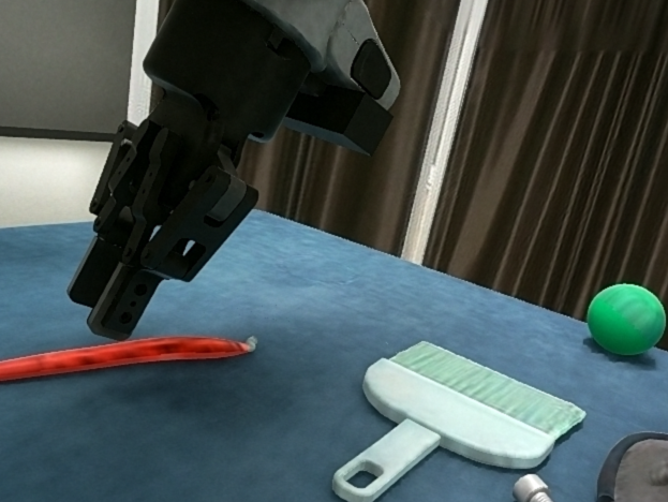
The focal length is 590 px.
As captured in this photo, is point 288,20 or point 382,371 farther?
point 382,371

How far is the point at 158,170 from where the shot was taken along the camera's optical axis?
28.7 centimetres

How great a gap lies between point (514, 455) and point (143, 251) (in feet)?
0.707

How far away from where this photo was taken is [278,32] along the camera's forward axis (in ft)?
0.950

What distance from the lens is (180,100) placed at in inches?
12.16

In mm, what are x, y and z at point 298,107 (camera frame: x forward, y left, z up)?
(353, 21, 84)

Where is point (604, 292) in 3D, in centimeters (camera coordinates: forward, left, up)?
(52.7, -24.1, -3.7)

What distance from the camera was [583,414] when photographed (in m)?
0.379

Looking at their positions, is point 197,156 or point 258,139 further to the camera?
point 258,139

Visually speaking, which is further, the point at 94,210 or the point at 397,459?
the point at 94,210

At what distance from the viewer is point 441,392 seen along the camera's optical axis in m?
0.363

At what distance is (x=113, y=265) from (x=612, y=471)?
0.291 metres

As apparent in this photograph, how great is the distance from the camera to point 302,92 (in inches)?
13.94

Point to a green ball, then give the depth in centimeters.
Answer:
(639, 324), 49.7 centimeters

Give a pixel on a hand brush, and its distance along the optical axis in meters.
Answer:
(492, 422), 0.338 meters

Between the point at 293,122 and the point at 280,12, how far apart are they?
0.316 ft

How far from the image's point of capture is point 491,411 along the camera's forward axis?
0.351 m

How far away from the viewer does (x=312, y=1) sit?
0.281 meters

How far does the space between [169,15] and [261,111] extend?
0.206 ft
